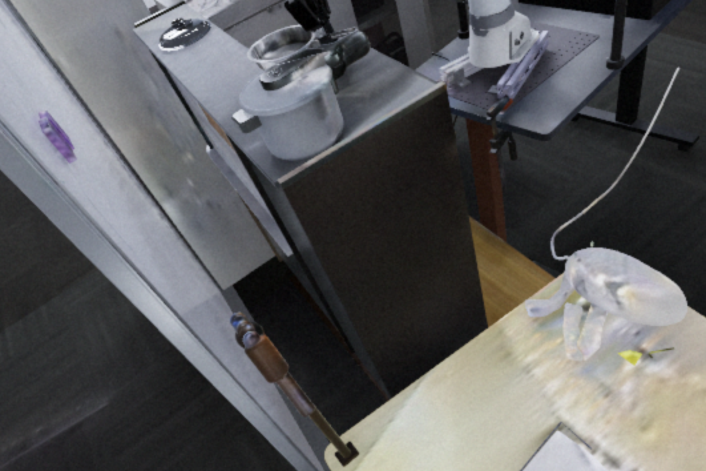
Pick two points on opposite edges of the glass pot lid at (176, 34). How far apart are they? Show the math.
Actual span ≈ 11.6 cm
Edge pixels: (158, 44), (205, 21)
Span in pixels = √((205 − 158)² + (44 − 21)²) = 52 px
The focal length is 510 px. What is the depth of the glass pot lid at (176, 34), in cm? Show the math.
Depth = focal length × actual span ÷ span in pixels = 510 × 11.6 ÷ 52 = 113.8 cm
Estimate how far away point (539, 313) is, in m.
1.082
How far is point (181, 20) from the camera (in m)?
1.108
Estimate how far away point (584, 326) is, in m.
1.027
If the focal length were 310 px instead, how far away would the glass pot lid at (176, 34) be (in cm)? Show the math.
Depth = focal length × actual span ÷ span in pixels = 310 × 11.6 ÷ 52 = 69.2 cm
